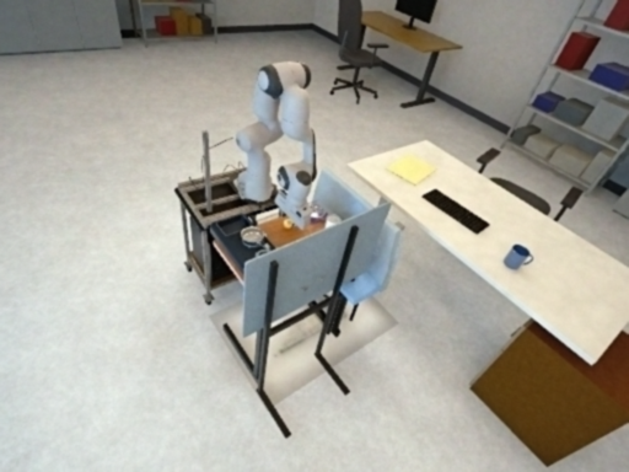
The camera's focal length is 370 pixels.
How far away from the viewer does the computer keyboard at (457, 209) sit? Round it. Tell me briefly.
The depth is 201 cm.

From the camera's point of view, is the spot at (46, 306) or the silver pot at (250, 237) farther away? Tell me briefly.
The spot at (46, 306) is the more distant one.

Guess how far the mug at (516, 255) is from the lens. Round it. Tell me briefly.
It's about 170 cm away.

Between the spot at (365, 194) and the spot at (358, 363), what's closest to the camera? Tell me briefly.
The spot at (358, 363) is closer to the camera.

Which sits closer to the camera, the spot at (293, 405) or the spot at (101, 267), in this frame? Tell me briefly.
Going with the spot at (293, 405).

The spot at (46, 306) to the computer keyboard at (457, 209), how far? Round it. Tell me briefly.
230 cm

